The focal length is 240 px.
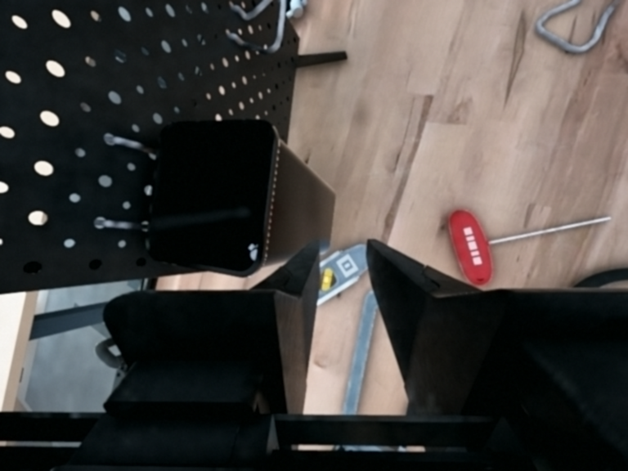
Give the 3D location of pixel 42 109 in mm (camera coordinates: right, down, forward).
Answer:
(-134, -62, 117)

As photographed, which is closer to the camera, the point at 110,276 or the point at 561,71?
the point at 110,276

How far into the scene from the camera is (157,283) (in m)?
0.43

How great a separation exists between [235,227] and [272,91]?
0.554 feet

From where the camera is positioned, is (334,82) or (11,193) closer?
(11,193)

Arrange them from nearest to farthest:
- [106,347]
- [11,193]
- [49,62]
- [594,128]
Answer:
[11,193], [594,128], [106,347], [49,62]

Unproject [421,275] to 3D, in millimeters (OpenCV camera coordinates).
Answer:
(31, 12, 68)

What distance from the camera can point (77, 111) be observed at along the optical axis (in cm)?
12.8

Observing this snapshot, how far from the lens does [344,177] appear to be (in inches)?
12.07

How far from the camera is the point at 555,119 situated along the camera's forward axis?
0.23m

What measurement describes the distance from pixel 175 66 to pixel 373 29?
259mm

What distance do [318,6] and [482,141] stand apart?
292 mm

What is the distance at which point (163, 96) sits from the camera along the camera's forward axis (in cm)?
16.7

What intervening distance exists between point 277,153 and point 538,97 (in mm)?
280

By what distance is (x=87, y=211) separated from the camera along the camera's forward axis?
13.6 cm

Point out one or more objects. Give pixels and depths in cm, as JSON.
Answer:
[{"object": "red handled screwdriver", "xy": [464, 228], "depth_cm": 24.1}, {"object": "grey hacksaw", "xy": [365, 325], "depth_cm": 27.8}, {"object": "silver wire hook", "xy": [561, 44], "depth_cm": 22.7}]

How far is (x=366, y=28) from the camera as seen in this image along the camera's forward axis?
0.30 meters

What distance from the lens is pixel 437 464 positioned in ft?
0.12
